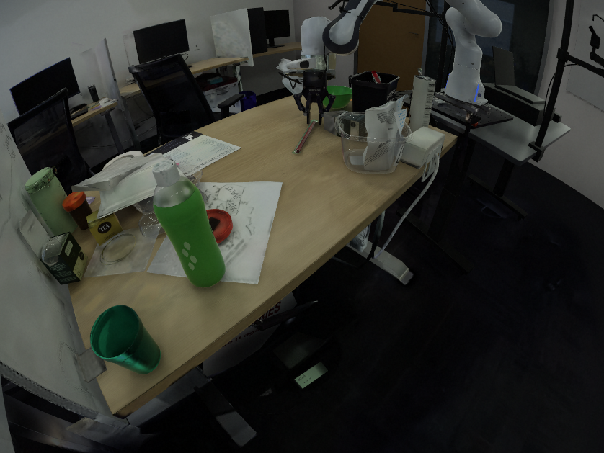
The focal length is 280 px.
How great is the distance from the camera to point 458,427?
0.749 metres

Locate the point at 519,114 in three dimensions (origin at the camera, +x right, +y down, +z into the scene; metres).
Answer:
(1.091, -0.567, 1.006)

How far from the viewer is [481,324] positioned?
1075 mm

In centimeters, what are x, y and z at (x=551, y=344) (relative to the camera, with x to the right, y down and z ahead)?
(129.4, 58.9, 91.6)

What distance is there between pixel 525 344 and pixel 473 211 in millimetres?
1002

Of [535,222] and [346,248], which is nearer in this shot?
[346,248]

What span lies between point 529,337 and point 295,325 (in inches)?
47.00

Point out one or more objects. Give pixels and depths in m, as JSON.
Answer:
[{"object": "clear plastic container", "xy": [360, 153], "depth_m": 0.600}, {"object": "dark green cup", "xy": [112, 336], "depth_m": 0.294}, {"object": "white packet", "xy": [104, 176], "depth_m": 0.465}, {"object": "dark green tea box", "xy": [64, 250], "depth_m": 0.385}, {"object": "open laptop computer", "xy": [500, 55], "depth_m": 1.045}]

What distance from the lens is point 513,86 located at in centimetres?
116.9

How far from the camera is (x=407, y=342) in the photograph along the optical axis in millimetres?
1057

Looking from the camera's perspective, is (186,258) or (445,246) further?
(445,246)

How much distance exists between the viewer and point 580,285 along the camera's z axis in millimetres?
1132

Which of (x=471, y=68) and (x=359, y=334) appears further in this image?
(x=359, y=334)

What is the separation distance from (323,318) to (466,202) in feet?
4.515

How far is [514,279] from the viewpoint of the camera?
1.240m

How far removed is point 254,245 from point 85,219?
445mm

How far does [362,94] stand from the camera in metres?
0.770

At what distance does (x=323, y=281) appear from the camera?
1.318 m
